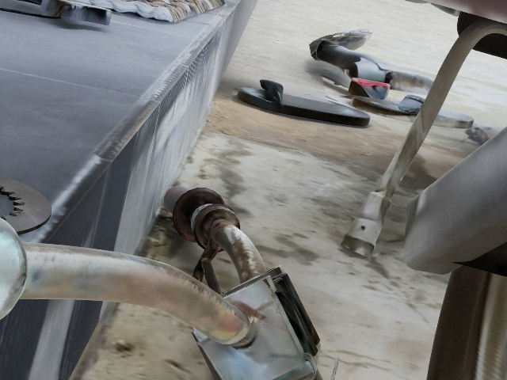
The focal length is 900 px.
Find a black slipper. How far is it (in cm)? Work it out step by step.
Pixel: (298, 108)
Edge pixels: (246, 87), (362, 126)
Size in pixels = sqrt((362 - 246)^2 + (126 - 87)^2) = 122 px
Physical size: about 23.8 cm
Depth = focal length * physical size / size in pixels = 900 * 23.8 / 122 = 175.6 cm
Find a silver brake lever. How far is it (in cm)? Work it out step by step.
Pixel: (98, 13)
Edge pixels: (41, 4), (110, 17)
Size in pixels = sqrt((110 - 41)^2 + (17 - 4)^2) = 70 px
Physical size: about 8.2 cm
Depth = focal length * physical size / size in pixels = 900 * 8.2 / 70 = 105.4 cm
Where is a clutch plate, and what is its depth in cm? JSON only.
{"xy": [33, 206], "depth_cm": 47.0}
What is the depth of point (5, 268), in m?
0.32
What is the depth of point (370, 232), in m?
1.02
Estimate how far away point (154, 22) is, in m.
1.24
